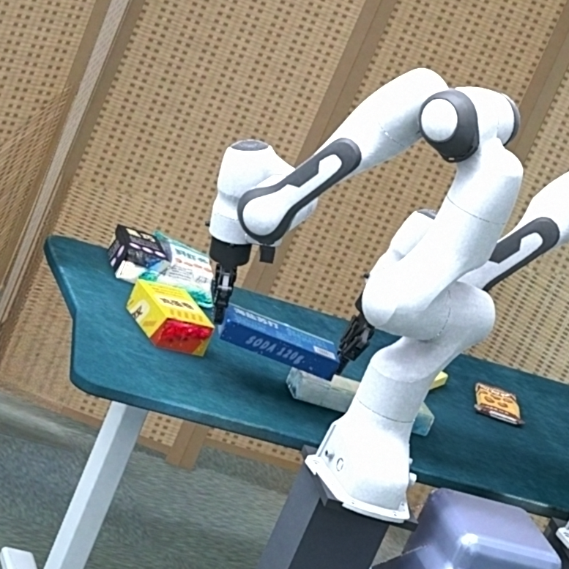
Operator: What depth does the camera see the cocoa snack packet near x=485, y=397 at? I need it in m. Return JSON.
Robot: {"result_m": 4.61}
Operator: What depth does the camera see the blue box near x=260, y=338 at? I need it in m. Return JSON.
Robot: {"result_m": 4.11}
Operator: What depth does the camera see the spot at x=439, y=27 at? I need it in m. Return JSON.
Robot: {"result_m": 5.24}
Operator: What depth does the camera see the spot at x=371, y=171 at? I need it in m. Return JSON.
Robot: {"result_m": 5.35}
